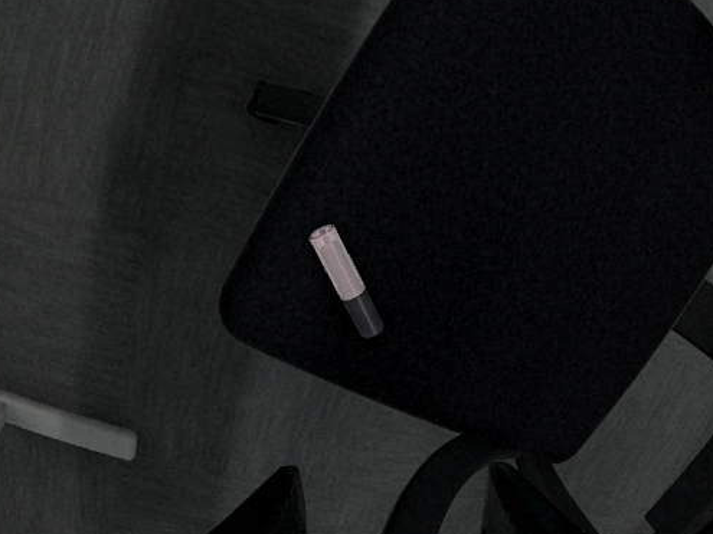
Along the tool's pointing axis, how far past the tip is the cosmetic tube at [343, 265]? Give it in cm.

about 27 cm

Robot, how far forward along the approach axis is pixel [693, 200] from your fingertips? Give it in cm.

about 34 cm

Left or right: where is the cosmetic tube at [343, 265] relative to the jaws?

left

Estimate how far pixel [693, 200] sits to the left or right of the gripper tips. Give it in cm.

28 cm right

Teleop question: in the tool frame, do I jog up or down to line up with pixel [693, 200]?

down

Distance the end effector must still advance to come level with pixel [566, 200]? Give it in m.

about 0.32 m

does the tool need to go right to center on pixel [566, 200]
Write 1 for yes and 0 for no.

1

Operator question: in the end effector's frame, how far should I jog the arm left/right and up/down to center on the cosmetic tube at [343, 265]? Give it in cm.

3 cm left, then 5 cm down

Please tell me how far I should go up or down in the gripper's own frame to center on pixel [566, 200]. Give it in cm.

2 cm down

